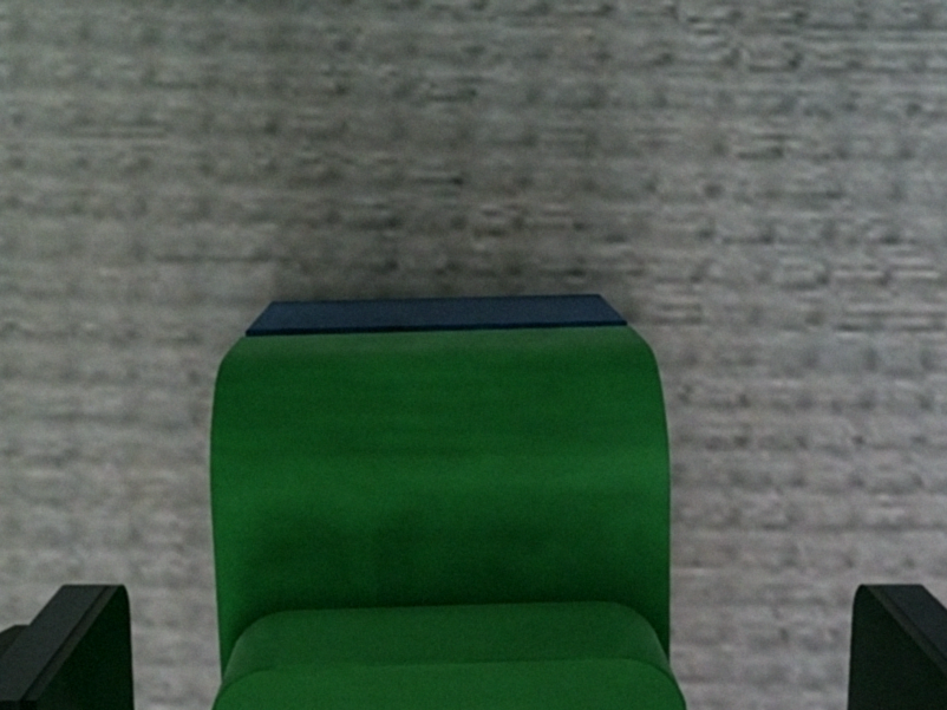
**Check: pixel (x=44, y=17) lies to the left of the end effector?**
yes

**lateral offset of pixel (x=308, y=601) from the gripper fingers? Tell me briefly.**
That's 2.4 cm to the left.

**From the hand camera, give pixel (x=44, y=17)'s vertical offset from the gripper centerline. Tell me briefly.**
8.2 cm up in the tool frame.

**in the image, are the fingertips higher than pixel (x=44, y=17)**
No.

